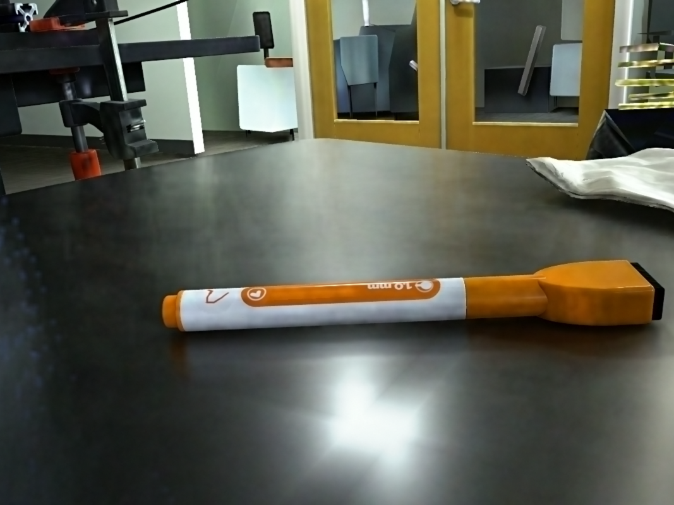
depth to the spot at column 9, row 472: 119 mm
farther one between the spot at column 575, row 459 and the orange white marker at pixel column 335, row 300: the orange white marker at pixel column 335, row 300
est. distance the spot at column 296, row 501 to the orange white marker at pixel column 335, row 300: 63 mm
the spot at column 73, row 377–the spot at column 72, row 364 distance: 7 mm
